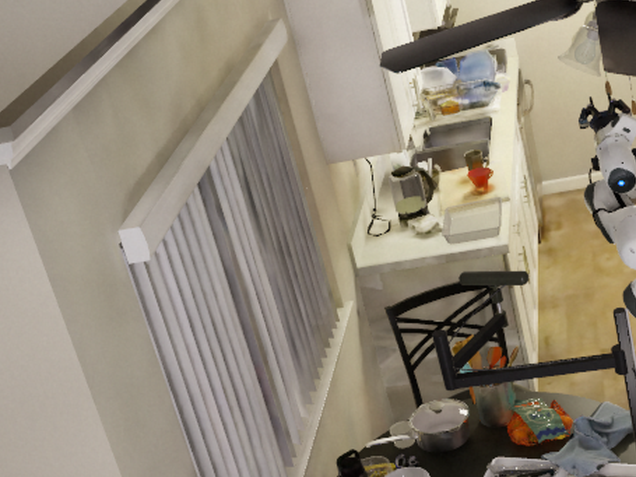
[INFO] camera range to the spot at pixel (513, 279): 290 cm
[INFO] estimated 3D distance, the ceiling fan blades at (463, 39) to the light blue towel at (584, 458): 135 cm
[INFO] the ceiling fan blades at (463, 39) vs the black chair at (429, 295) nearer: the ceiling fan blades
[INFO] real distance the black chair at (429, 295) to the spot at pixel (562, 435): 110 cm
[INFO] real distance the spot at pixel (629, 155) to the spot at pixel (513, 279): 50 cm
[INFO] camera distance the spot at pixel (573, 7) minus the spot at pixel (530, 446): -75 cm
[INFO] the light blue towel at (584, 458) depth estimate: 379 cm
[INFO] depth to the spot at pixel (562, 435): 400 cm
